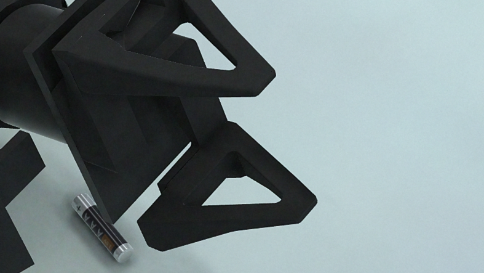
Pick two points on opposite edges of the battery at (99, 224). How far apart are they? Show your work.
Actual size: about 4.4 cm
Opposite edges: (76, 196), (128, 258)
Size in pixels = sqrt((128 - 76)^2 + (258 - 196)^2) = 81 px
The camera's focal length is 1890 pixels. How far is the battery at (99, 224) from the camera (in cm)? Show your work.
Distance = focal length * actual size / size in pixels = 1890 * 4.4 / 81 = 102.7 cm
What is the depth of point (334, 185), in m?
1.015
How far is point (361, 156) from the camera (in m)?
1.027
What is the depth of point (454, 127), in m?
1.041
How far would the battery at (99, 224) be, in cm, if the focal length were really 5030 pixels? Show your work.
Distance = focal length * actual size / size in pixels = 5030 * 4.4 / 81 = 273.2 cm
